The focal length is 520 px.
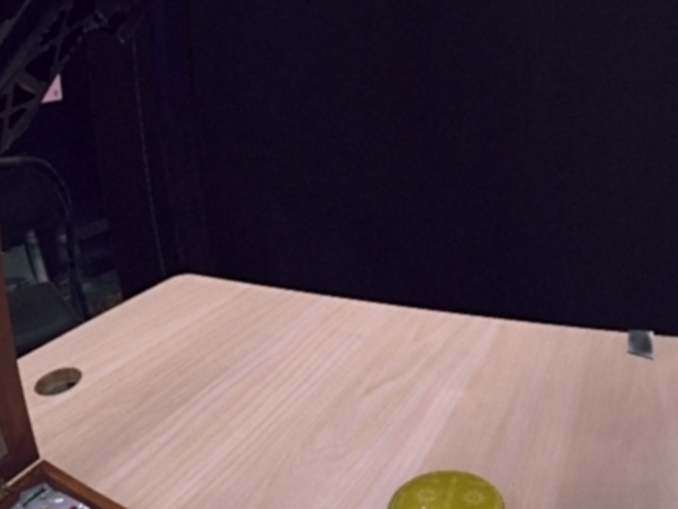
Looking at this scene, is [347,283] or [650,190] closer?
[650,190]

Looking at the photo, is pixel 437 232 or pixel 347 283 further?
pixel 347 283

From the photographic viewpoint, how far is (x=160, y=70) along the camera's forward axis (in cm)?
153.9

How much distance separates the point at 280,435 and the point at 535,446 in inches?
6.50

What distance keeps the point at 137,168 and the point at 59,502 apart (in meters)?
1.46

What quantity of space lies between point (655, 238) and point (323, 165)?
90.5 centimetres

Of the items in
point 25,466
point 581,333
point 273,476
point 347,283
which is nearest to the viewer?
point 25,466

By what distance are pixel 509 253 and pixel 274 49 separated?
0.90 m

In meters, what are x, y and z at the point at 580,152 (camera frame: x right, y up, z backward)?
(0.537, 0.229, -1.051)

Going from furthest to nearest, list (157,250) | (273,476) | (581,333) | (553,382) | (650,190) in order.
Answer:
(157,250), (650,190), (581,333), (553,382), (273,476)

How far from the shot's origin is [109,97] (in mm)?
1398

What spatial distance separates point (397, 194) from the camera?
131.5 centimetres

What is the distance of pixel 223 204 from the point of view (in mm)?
1754

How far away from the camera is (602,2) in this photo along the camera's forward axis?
915mm

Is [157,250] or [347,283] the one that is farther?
[157,250]

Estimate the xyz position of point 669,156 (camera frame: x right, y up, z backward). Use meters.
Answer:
(0.725, 0.216, -0.963)

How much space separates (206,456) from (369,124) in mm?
1097

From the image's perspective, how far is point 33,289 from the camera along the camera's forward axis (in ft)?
4.05

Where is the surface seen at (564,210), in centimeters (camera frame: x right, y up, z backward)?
(51.9, 10.0, -111.4)

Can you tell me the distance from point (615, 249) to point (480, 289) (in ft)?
1.17

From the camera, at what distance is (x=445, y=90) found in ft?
3.80

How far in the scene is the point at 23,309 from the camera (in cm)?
110.7

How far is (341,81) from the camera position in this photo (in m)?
1.31
